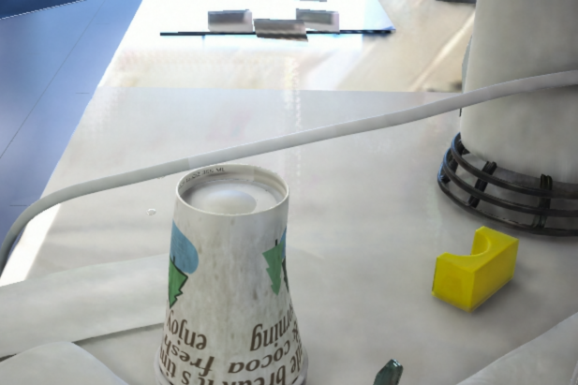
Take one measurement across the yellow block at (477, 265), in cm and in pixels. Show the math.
Actual size ≈ 7.0 cm
Edges: (438, 298), (511, 237)
Size in pixels = √((511 − 438)² + (298 − 237)²) = 95 px
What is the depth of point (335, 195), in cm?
73.0
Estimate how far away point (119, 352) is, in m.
0.545
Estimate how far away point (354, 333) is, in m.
0.561
